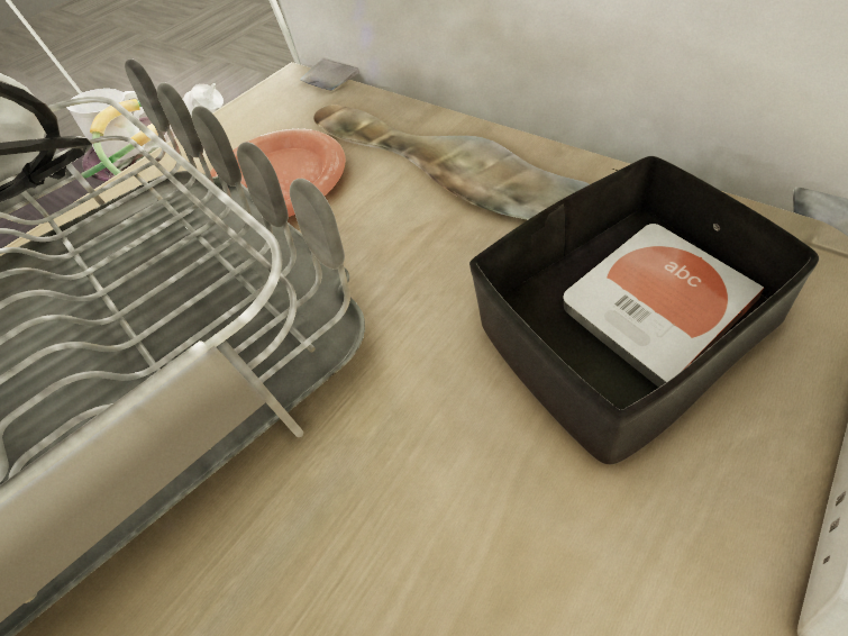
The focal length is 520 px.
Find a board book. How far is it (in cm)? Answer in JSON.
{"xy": [636, 301], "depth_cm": 34.5}
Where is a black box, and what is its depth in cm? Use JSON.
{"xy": [565, 388], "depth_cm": 28.1}
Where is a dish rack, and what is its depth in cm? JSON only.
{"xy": [198, 398], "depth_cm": 24.5}
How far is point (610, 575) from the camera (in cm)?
26.4
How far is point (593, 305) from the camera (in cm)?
34.7
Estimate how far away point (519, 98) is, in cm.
52.2
